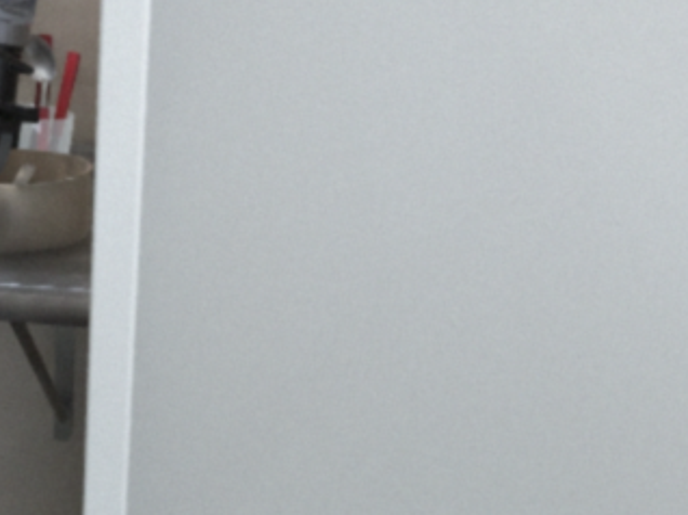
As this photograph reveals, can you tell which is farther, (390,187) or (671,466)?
(671,466)

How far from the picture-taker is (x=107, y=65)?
2.991 ft

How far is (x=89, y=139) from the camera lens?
1.693 metres

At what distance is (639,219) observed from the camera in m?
0.965

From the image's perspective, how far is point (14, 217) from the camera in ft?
4.301

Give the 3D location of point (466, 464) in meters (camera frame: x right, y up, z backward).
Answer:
(0.096, -0.164, -1.021)

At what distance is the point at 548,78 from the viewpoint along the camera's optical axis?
93.4 centimetres

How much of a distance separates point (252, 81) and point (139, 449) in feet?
1.010

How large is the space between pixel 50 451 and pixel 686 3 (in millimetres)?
1207

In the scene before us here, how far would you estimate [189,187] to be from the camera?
951 mm

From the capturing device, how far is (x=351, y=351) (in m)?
0.992

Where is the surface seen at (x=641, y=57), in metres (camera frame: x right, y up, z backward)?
(0.206, 0.139, -0.931)

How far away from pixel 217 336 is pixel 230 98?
0.184 meters

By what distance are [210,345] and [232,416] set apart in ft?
0.205

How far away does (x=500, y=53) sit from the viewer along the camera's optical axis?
0.928m

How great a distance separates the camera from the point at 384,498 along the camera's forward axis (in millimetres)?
1029

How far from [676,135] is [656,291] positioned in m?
0.117

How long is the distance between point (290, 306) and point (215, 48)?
0.661ft

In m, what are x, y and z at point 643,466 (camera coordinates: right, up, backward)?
(0.233, -0.164, -1.024)
